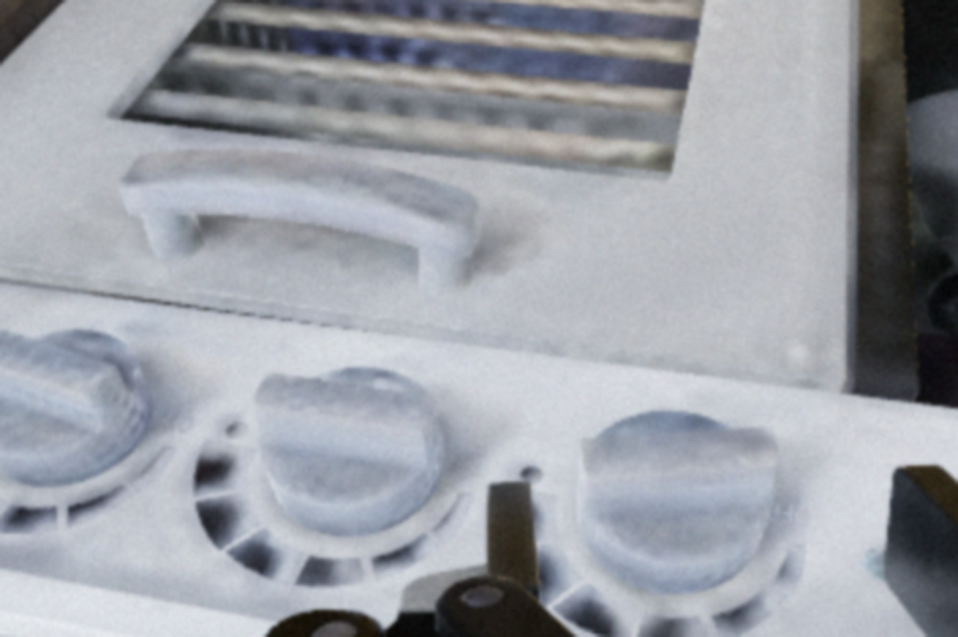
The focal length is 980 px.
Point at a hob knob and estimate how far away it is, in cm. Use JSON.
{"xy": [657, 499], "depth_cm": 19.6}
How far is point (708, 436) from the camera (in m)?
0.19
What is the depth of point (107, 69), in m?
0.34
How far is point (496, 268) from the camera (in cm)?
27.1
